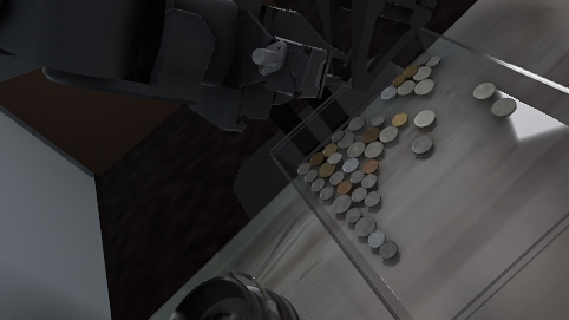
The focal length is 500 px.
Taking the surface at (x=218, y=112) as the reference, the clear plastic tray at (x=491, y=204) is farther away by 13.4cm.
Taking the surface at (x=230, y=67) as the reference, the surface at (x=254, y=193) is farther away by 115.1cm.
Taking the surface at (x=44, y=12) as the reference, the surface at (x=326, y=188) is farther away by 33.0cm.
The distance from the camera to the surface at (x=249, y=64) is 28.4cm.
The direct distance between the surface at (x=326, y=188) and the surface at (x=249, y=64) works out to 32.0cm.
From the viewpoint of this photo, the surface at (x=72, y=82) is 26.8cm away.
Going straight from the surface at (x=218, y=112) to the clear plastic tray at (x=491, y=204) covers 27.5cm.
